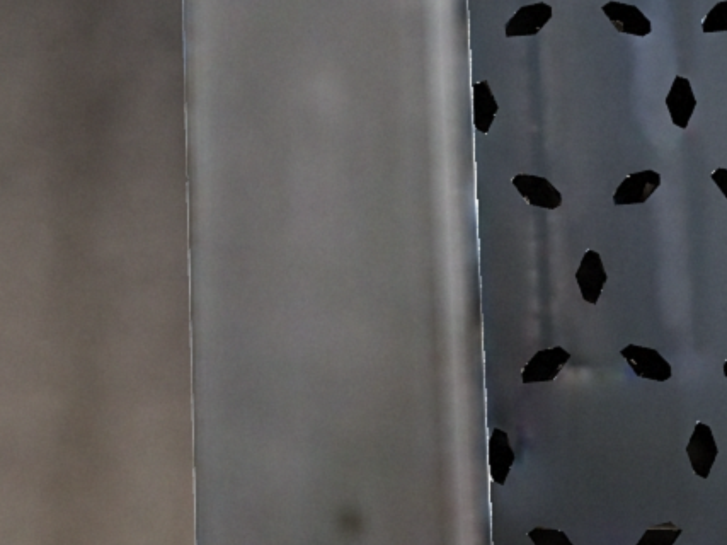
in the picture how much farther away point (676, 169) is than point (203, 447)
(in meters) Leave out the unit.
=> 0.079
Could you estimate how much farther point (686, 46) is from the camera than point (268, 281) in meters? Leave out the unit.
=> 0.079
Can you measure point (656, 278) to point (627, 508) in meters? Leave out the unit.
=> 0.031
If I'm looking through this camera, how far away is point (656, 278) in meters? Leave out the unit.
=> 0.195
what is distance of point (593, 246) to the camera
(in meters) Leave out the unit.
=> 0.195
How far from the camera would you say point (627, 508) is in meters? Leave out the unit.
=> 0.191
